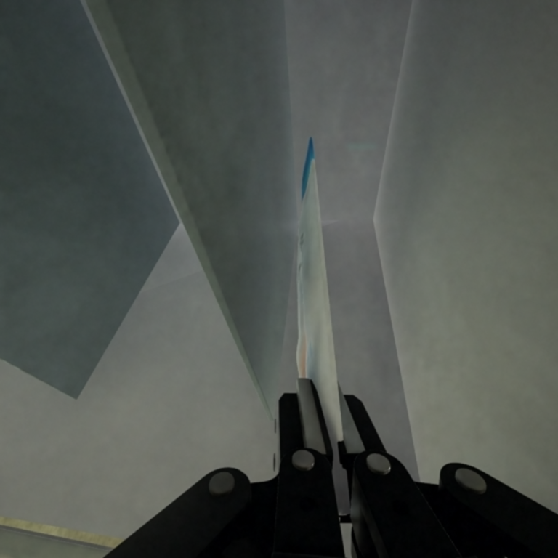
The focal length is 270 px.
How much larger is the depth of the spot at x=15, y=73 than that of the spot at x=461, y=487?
0.174 m
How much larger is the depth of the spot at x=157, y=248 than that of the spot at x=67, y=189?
0.154 m
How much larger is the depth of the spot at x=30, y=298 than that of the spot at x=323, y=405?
0.159 m
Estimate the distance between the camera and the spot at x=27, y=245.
0.244 m
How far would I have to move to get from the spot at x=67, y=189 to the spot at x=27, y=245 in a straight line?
0.073 m
